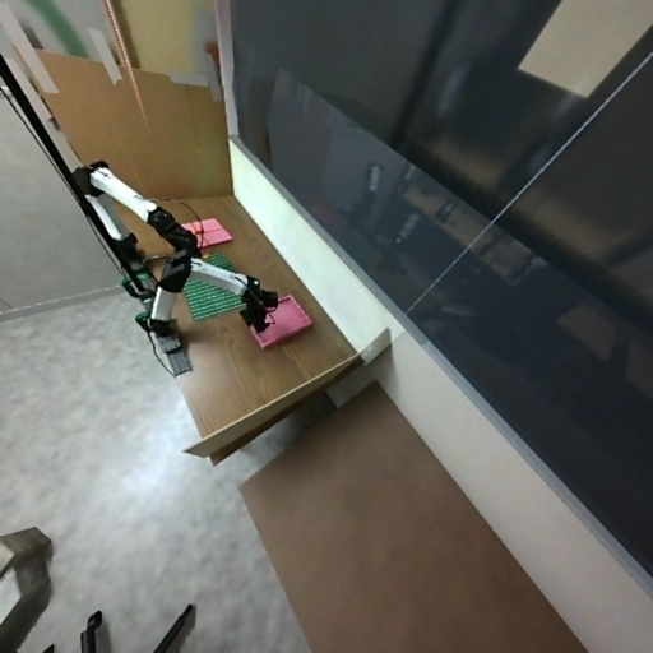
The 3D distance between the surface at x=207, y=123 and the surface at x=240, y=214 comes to 1.6 ft.
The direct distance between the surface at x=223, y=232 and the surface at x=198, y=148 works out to 1.8 ft.
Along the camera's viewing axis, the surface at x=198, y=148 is 4.4 ft out.
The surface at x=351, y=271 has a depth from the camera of 3.2 ft.
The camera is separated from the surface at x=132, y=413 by 4.4 ft.
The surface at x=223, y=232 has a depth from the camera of 4.5 ft.
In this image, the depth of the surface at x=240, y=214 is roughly 5.1 ft.
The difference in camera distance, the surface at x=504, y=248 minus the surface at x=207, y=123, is -2.4 ft.
